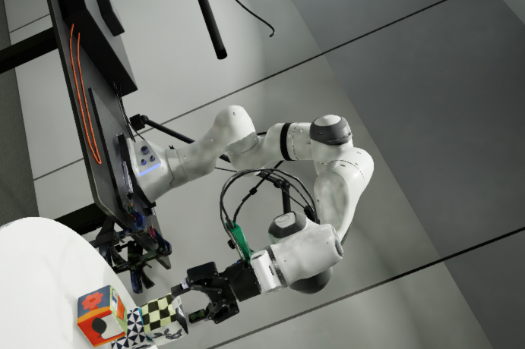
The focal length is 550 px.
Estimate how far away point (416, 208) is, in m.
2.418
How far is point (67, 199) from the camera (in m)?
2.964
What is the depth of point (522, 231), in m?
2.255
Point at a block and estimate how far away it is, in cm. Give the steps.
Position in the image: (165, 315)
Opposite edges: (156, 299), (171, 341)
Apparent size = √((171 − 156)² + (341 − 299)²) = 45 px
Real size ≈ 10.1 cm
Depth = focal length × real size / apparent size = 550 × 10.1 / 45 = 123.4 cm
